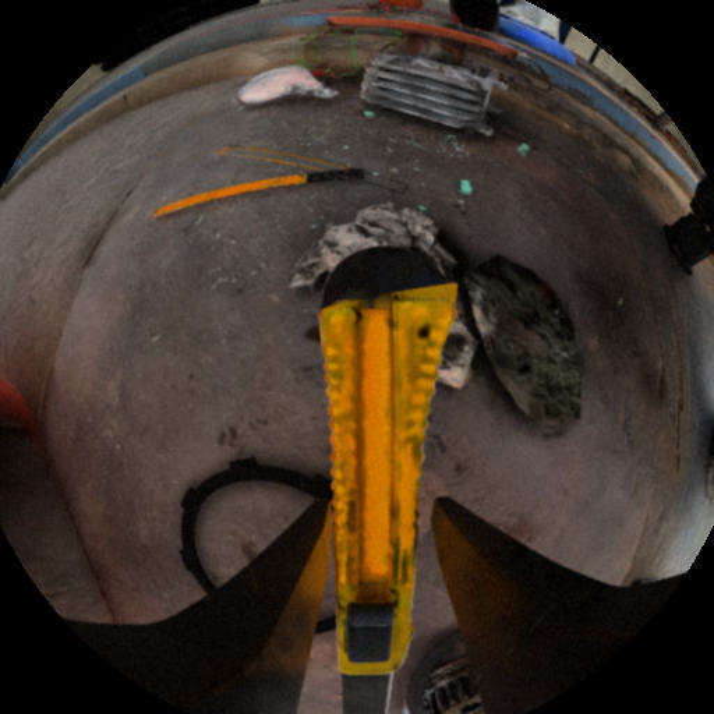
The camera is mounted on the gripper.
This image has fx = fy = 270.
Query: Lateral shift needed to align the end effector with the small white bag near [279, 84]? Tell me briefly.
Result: Just about 9.2 centimetres to the left.
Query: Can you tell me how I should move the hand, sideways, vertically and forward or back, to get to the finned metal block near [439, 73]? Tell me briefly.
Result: 6.7 centimetres to the right, 28.3 centimetres up and 10.6 centimetres forward.
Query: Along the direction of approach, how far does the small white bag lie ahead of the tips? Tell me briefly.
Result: Close to 16.2 centimetres.
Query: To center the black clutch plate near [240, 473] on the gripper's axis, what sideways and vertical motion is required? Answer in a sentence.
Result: Shift 6.5 centimetres to the left and 1.9 centimetres down.
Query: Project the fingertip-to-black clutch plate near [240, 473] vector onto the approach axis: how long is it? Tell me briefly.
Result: About 4.6 centimetres.
